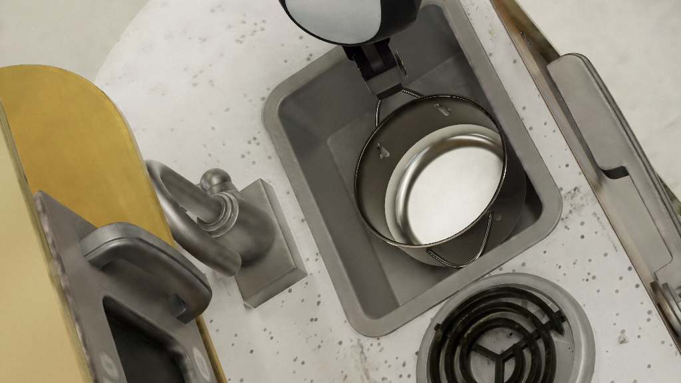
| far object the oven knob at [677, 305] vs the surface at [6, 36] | The surface at [6, 36] |
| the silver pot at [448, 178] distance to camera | 5.1 feet |
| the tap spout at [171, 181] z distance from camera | 4.7 feet |
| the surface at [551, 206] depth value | 4.7 feet |
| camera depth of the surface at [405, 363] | 4.7 feet |
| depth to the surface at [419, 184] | 5.2 feet |
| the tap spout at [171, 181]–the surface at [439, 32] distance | 0.9 feet |
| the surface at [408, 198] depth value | 5.2 feet |
